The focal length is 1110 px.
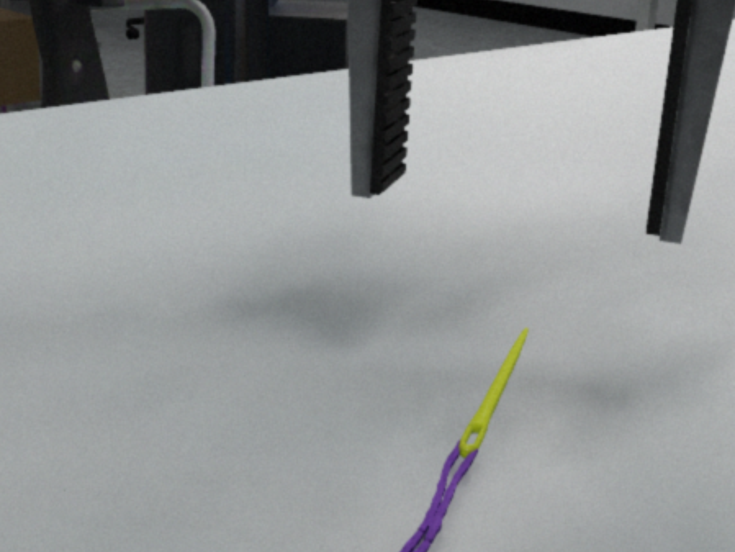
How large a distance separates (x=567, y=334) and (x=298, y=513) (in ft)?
0.370

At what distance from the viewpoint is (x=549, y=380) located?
0.275 metres

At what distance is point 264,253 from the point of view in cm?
35.0

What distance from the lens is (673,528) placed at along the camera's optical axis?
0.715 ft

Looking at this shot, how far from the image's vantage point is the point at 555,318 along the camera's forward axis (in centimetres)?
31.2

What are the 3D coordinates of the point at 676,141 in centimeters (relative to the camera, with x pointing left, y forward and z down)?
(-6.5, 23.5, -2.8)

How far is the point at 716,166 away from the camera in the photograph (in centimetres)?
47.9

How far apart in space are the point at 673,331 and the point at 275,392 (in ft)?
0.377

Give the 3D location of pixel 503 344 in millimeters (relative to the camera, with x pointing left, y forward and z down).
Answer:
(-35, 294, 18)

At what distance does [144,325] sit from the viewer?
0.294 m

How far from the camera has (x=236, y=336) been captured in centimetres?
29.0

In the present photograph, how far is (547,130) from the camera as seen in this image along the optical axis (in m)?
0.529

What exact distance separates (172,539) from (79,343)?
0.295 ft

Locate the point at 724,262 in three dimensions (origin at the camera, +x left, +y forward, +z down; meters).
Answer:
(-0.115, 0.363, -0.005)

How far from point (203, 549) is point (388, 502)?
0.038m

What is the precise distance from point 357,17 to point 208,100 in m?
0.321

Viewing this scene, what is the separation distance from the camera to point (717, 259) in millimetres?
365
